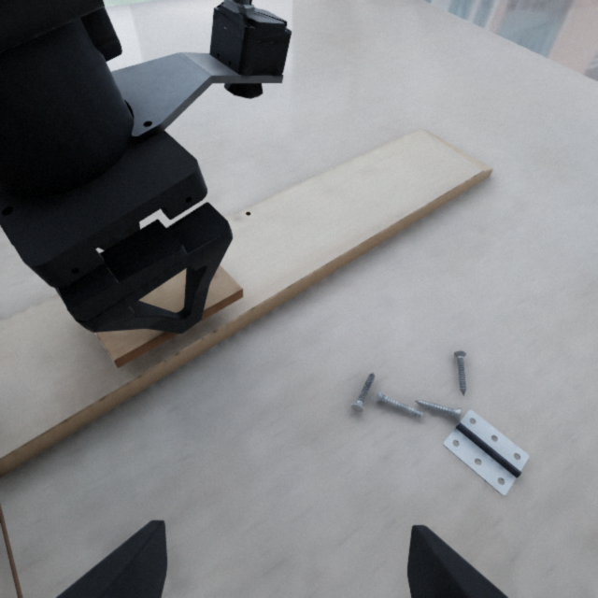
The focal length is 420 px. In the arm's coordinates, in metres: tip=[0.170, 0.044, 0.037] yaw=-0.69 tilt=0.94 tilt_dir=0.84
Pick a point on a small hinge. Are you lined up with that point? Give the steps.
Small hinge: at (504, 459)
Going straight down, the gripper lands at: (273, 591)
Error right in the image ~ 0.122 m
Error up in the image ~ 0.060 m
Image right, in the arm's axes = (cos(yaw), sin(yaw)) = (cos(-0.69), sin(-0.69)) = (0.771, -0.637)
Image up, in the arm's axes = (-sin(yaw), cos(yaw)) = (0.637, 0.771)
Move = error right * image right + error up * image up = 0.122 * (0.771, -0.637) + 0.060 * (0.637, 0.771) = (0.132, -0.031) m
New position = tip + move = (0.170, 0.044) + (0.132, -0.031) = (0.302, 0.013) m
Distance to move = sqrt(0.132**2 + (-0.031)**2) = 0.136 m
Lined up (within 0.02 m)? 0.136 >= 0.02, so no
